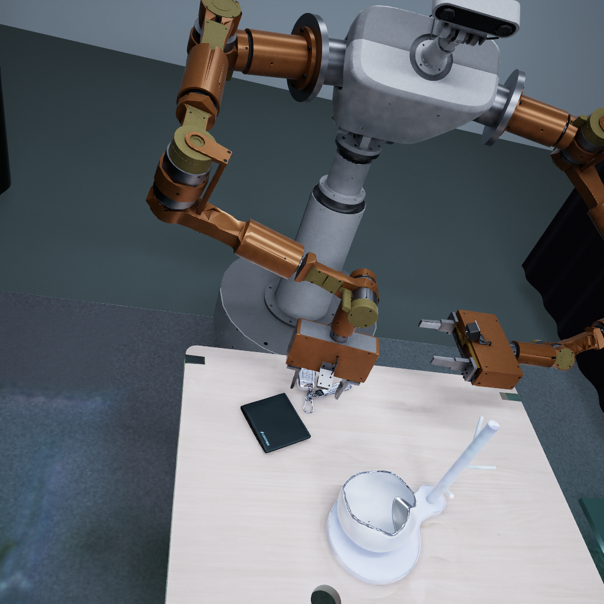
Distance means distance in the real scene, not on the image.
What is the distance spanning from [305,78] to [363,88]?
11.7 cm

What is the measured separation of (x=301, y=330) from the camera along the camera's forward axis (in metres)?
1.009

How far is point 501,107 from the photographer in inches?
47.52

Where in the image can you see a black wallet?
(265,423)

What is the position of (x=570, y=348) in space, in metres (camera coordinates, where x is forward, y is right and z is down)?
(1.104, 0.525, 0.091)

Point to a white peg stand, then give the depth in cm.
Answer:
[357, 557], 94.2 cm

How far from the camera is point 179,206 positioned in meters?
0.793

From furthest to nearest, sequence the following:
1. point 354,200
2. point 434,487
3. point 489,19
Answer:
point 354,200
point 434,487
point 489,19

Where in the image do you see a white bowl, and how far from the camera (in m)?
[388,519], 0.997 m

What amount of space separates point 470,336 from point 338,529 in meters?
0.413

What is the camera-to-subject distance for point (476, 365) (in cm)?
100.3

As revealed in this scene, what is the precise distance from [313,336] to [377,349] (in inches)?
4.74

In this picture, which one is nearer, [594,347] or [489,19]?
[489,19]

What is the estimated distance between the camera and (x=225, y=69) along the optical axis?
0.904m

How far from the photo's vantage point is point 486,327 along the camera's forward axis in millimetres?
1086

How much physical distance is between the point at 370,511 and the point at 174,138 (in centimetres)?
70.6

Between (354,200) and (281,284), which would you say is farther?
(281,284)

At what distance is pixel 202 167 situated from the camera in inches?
28.98

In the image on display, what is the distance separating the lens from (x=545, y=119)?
47.58 inches

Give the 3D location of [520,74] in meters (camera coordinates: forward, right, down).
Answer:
(1.184, 0.459, -0.479)
